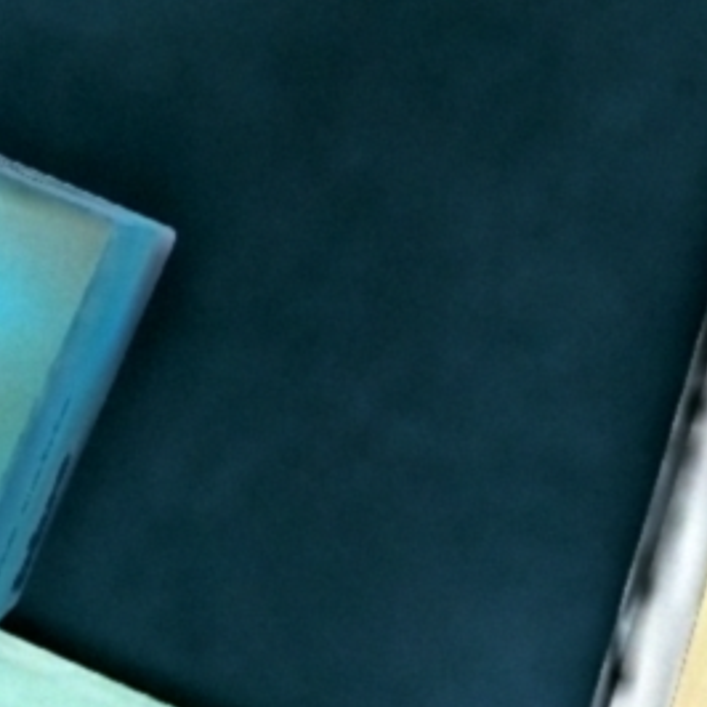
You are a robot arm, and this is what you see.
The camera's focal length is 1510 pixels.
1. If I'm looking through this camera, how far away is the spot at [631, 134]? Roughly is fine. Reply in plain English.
27 centimetres from the camera.
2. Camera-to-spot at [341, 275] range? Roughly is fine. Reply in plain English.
Maybe 27 centimetres.
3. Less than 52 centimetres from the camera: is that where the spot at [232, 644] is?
yes
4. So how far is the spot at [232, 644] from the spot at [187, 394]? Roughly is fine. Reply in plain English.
~4 centimetres
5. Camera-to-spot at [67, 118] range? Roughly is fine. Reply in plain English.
I'd say 26 centimetres.
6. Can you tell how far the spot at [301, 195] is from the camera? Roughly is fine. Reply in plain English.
The spot at [301, 195] sits about 26 centimetres away.
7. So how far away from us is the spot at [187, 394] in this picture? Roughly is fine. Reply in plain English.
That's 26 centimetres.
